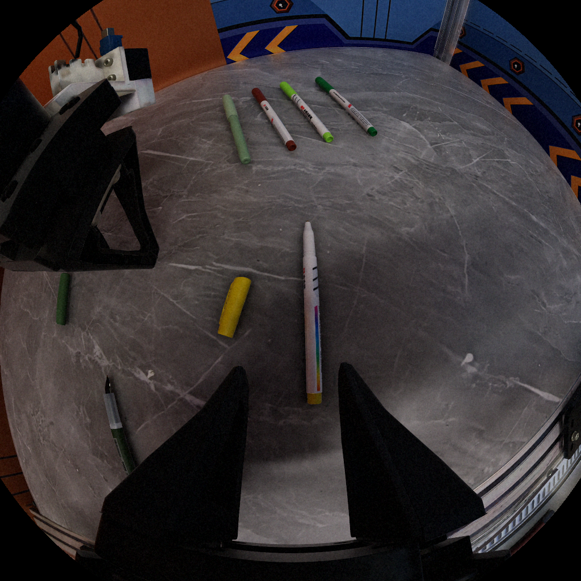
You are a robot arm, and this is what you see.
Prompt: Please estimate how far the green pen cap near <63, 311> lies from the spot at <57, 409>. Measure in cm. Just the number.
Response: 11.6

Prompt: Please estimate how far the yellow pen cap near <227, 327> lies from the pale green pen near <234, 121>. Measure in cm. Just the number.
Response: 21.9

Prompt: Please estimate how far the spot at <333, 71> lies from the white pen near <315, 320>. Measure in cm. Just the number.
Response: 39.5

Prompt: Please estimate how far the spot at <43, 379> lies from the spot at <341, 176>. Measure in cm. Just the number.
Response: 40.4

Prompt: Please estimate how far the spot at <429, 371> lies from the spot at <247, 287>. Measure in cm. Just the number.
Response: 14.4

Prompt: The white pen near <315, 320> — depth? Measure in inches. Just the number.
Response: 5.9

